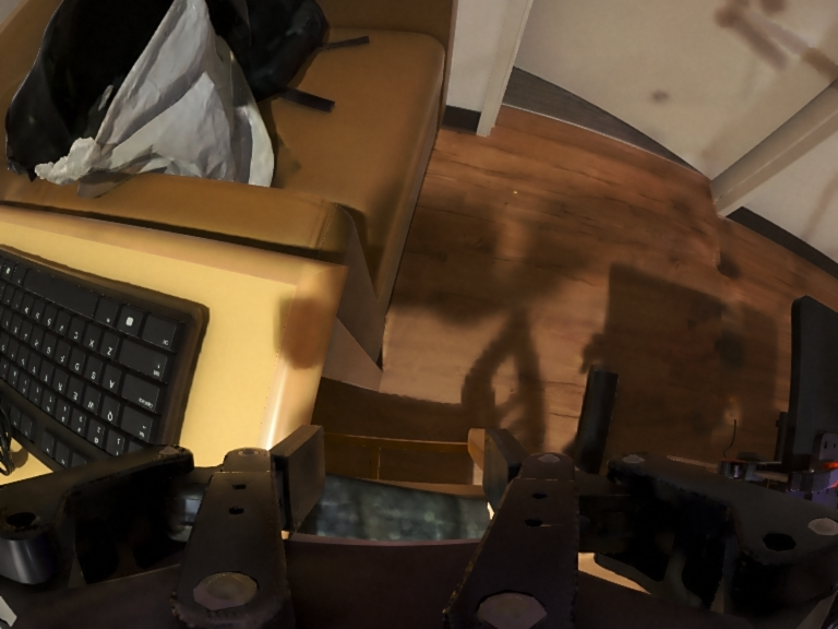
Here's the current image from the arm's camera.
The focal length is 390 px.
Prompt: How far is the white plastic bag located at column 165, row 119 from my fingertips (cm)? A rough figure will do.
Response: 42 cm

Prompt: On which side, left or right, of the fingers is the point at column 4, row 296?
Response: left

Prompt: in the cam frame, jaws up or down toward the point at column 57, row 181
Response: up

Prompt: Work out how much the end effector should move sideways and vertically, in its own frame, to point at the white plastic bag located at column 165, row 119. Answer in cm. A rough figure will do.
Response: left by 27 cm, up by 27 cm

